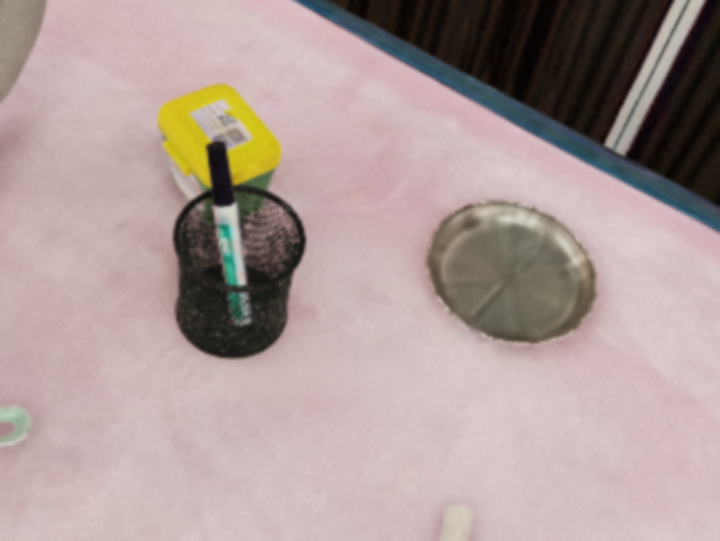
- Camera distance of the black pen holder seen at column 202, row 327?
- 0.791 m.
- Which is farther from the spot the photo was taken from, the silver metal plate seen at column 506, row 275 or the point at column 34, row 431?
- The silver metal plate seen at column 506, row 275.
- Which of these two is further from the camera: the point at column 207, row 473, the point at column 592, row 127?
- The point at column 592, row 127.
